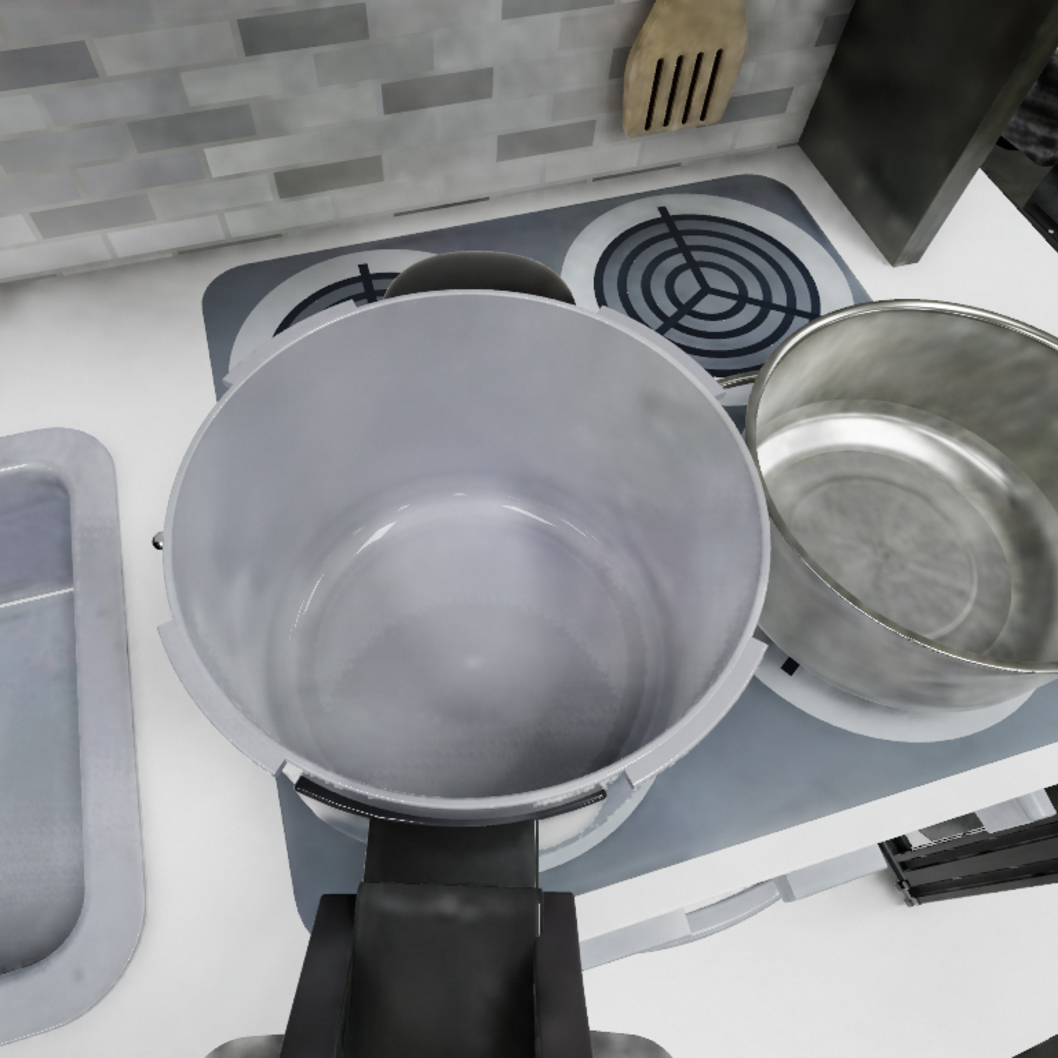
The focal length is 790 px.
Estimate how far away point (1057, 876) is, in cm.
50.5
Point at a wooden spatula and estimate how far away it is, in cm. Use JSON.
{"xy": [670, 62], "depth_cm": 30.1}
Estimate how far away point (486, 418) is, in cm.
22.8
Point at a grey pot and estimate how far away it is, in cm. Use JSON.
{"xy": [547, 594], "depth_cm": 24.2}
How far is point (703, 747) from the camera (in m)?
0.23
